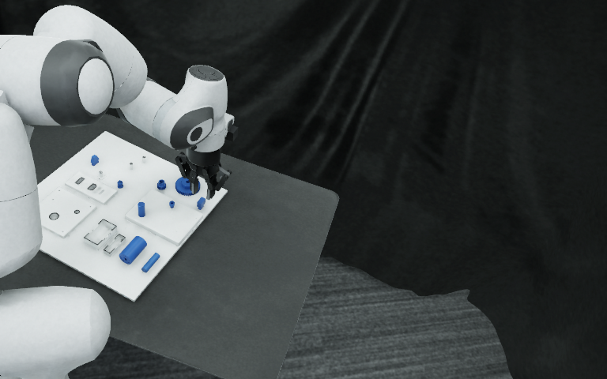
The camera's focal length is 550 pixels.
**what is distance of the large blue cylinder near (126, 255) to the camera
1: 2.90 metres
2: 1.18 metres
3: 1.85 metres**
2: 1.18 metres

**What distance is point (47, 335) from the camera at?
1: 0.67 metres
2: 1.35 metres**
1: 0.67 metres

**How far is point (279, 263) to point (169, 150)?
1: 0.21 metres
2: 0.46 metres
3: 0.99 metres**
2: 0.46 metres

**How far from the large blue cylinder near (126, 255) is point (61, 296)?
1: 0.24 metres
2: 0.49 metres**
2: 0.49 metres

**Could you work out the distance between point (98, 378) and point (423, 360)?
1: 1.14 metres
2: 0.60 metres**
1: 1.14 metres

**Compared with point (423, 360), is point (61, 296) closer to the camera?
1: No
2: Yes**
2: Yes

